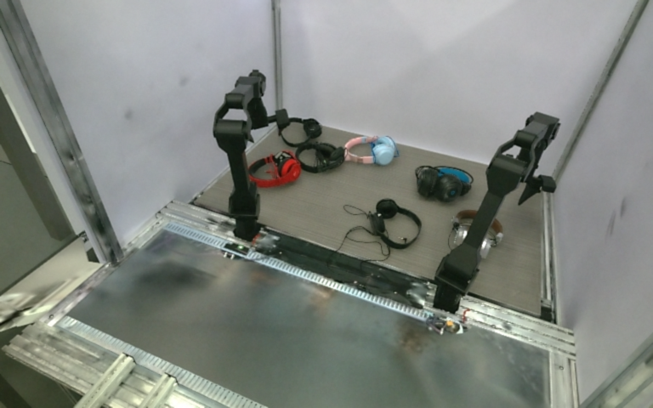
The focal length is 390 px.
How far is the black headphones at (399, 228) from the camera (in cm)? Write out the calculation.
True size ≈ 14.9 cm
Edge pixels: (375, 212), (416, 239)
Apparent size = sqrt((416 - 375)^2 + (239 - 212)^2) = 49 px
Distance = focal length * true size / apparent size = 390 * 14.9 / 49 = 118.6 cm
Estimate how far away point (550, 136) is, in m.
1.038
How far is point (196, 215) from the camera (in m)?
1.276
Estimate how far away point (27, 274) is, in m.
1.066
